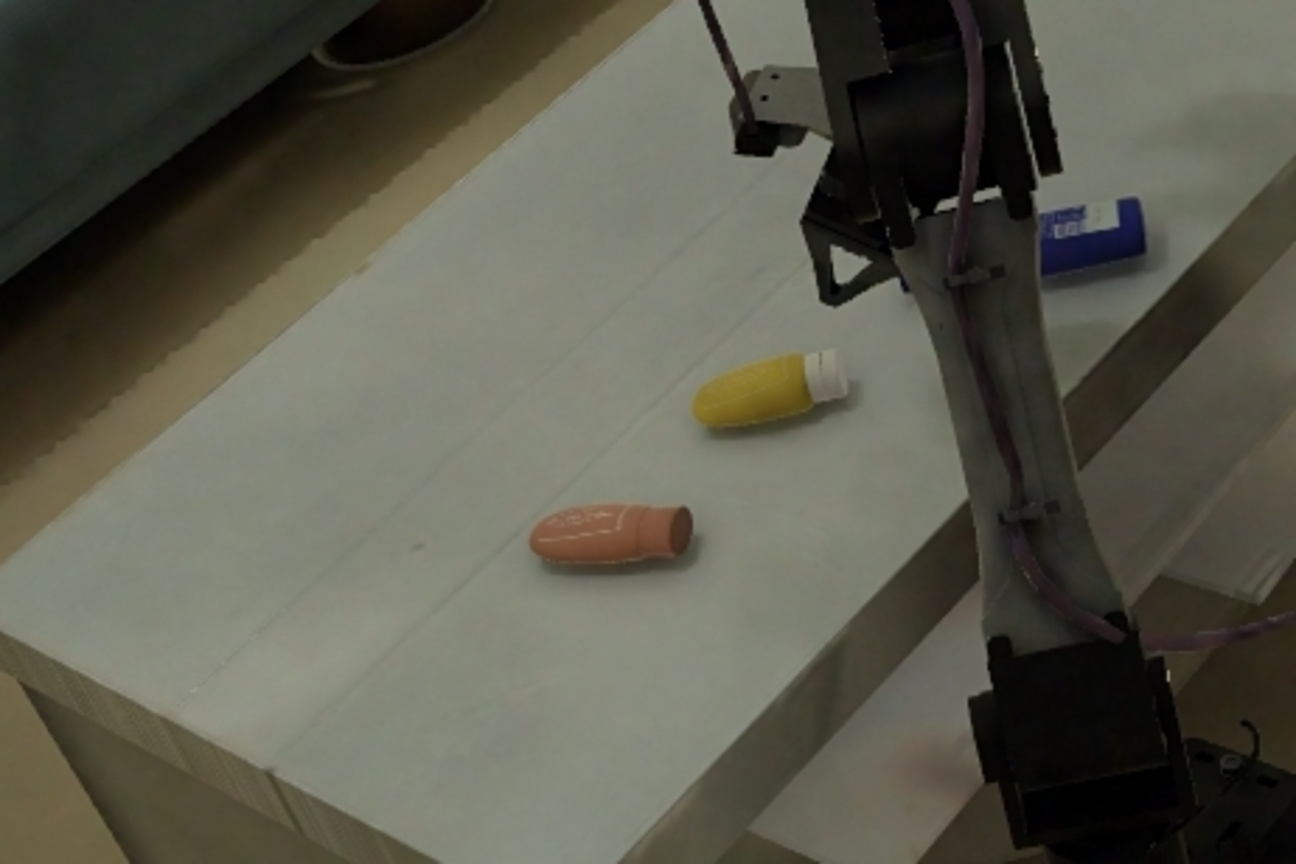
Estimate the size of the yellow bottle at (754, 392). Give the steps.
Actual span ≈ 9.9 cm
Edge pixels: (692, 408), (844, 370)
Span in pixels = √((844 - 692)² + (408 - 370)²) = 157 px
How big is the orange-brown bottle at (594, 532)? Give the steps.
Actual span ≈ 10.2 cm
Edge pixels: (530, 532), (692, 532)
Span in pixels = 692 - 530 = 162 px
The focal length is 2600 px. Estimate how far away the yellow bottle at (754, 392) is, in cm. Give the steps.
Distance from the camera = focal length × actual span / span in pixels = 2600 × 9.9 / 157 = 163.9 cm
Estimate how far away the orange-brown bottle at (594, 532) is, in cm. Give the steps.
Distance from the camera = focal length × actual span / span in pixels = 2600 × 10.2 / 162 = 163.7 cm
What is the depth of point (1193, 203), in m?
1.656
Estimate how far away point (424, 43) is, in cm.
303.7
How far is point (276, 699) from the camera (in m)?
1.565
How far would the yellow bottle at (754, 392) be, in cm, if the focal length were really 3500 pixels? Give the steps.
Distance from the camera = focal length × actual span / span in pixels = 3500 × 9.9 / 157 = 220.7 cm
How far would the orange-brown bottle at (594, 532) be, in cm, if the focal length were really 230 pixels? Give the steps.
Distance from the camera = focal length × actual span / span in pixels = 230 × 10.2 / 162 = 14.5 cm
